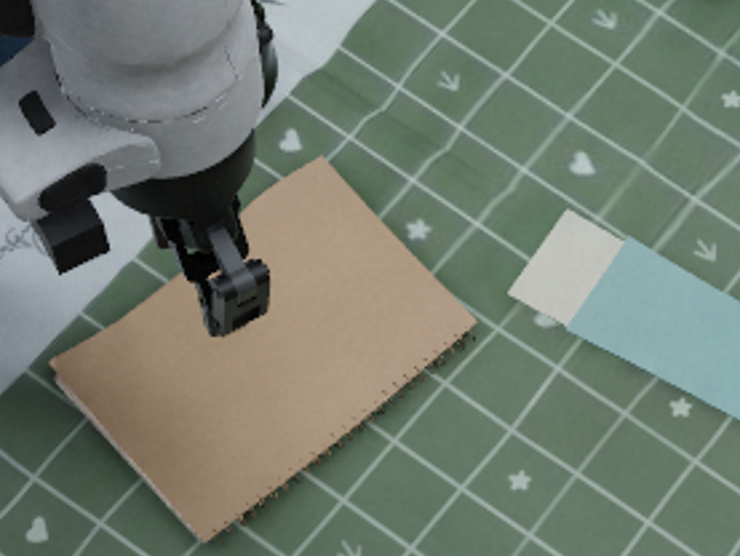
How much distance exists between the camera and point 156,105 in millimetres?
955

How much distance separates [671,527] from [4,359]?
0.39 meters

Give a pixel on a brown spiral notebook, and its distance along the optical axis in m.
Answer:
[329, 348], 1.310 m

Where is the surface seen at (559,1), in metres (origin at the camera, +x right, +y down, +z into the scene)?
(0.119, -0.173, 1.437)

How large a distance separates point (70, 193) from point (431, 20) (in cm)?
48.7

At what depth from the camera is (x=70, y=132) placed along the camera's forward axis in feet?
3.21

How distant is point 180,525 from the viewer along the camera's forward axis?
1.27 metres

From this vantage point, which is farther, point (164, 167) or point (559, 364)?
point (559, 364)

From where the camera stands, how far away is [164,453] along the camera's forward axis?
50.31 inches

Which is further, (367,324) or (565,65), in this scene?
(565,65)

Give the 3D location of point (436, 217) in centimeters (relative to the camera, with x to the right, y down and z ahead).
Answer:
(4.0, -3.6, 136.2)

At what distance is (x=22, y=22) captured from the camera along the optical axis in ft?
3.08

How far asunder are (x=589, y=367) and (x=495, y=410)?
0.06 metres

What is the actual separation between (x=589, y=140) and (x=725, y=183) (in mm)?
86

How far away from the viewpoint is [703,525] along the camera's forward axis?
1.27m

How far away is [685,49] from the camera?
1.42m

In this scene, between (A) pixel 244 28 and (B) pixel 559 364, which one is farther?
(B) pixel 559 364

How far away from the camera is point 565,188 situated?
1.37 m
